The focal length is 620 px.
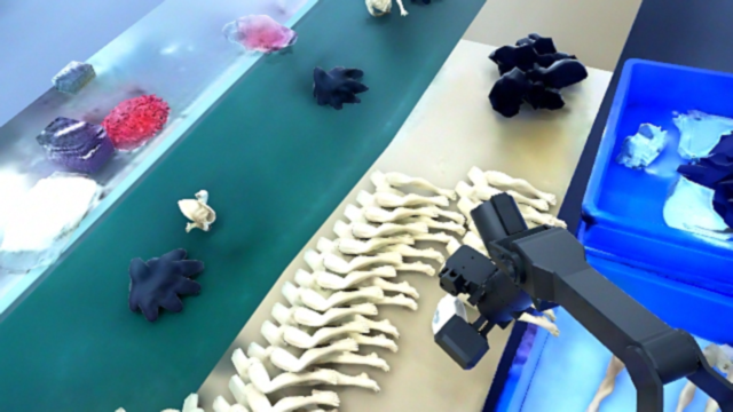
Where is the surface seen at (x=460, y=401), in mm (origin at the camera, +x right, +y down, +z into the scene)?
(134, 277, 874)

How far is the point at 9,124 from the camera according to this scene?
1418 mm

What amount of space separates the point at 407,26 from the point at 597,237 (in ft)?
2.645

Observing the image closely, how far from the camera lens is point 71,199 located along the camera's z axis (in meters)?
1.208

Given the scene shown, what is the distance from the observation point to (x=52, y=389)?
0.974 m

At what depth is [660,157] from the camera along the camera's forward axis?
3.931 feet

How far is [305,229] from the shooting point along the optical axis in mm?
1161

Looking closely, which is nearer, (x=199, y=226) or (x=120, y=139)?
(x=199, y=226)

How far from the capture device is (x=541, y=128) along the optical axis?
1.241 metres

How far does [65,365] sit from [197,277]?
250 mm

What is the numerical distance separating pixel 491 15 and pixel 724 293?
848mm

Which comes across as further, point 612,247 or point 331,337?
point 612,247

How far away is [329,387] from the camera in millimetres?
901

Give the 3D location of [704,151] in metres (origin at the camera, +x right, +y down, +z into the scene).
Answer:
(0.646, -0.104, 1.176)

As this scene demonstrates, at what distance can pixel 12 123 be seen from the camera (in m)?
1.420

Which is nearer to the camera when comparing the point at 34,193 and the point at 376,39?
the point at 34,193

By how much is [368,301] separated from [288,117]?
56.5 centimetres

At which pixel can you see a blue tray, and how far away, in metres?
[637, 234], 0.986 metres
